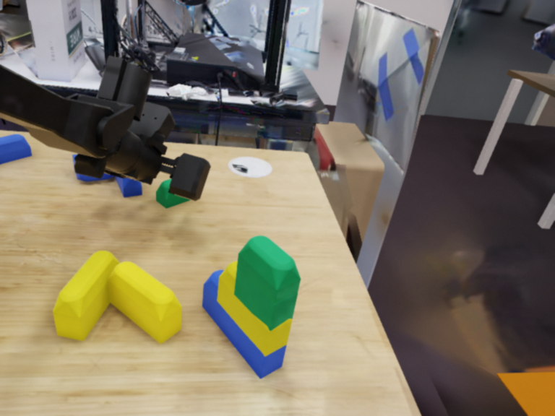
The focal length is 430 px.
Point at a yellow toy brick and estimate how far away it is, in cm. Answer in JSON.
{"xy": [266, 344], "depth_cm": 44.2}
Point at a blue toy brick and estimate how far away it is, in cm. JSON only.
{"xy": [259, 364], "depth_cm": 46.4}
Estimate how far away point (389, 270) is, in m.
1.905
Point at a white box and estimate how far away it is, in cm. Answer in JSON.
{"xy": [58, 33], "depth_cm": 95.0}
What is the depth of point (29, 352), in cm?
46.0
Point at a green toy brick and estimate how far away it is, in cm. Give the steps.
Position in the image: (256, 261)
Opposite edges: (246, 244), (295, 293)
Span in pixels = sqrt((295 - 246)^2 + (293 - 244)^2) = 69 px
True span ≈ 7.0 cm
Depth = focal length * true span / span in pixels = 430 * 7.0 / 69 = 43.6 cm
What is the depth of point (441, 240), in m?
2.173
